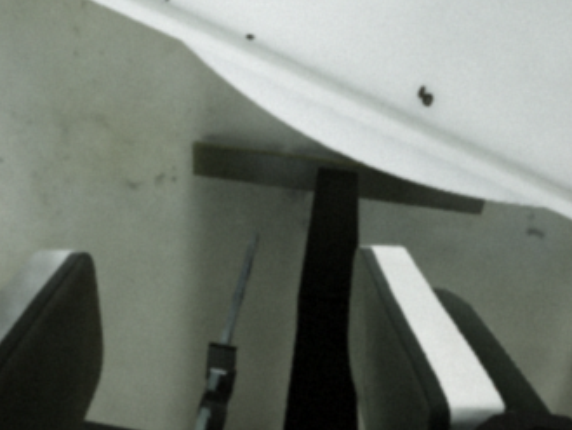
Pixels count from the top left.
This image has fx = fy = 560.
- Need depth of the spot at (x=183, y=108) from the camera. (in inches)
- 47.6 inches.
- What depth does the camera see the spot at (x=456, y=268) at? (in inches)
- 51.1 inches.
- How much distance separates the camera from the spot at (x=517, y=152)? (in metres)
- 0.442 metres.
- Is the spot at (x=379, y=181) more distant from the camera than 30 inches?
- Yes.
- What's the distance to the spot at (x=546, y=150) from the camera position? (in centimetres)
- 43.9 centimetres.
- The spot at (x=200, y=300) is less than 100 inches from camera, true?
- Yes.
